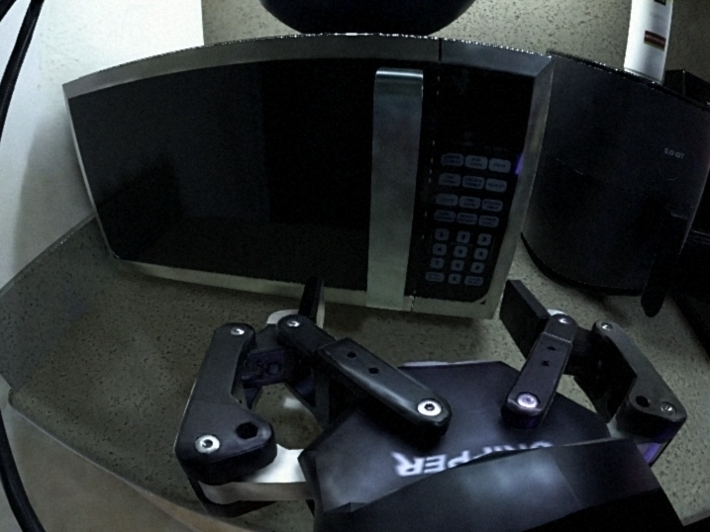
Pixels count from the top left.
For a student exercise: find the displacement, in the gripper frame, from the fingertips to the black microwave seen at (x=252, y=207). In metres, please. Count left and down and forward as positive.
+0.121, -0.006, +0.146
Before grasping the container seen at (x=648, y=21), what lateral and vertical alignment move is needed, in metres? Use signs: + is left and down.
-0.311, -0.248
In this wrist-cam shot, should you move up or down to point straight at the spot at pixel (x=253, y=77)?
up
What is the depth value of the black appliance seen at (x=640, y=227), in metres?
0.329
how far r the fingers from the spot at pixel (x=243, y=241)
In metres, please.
0.210
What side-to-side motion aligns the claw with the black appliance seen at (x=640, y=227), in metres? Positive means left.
-0.333
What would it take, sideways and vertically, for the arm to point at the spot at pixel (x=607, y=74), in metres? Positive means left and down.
-0.252, -0.166
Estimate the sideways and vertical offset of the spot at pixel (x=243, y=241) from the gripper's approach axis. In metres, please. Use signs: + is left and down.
+0.136, +0.031
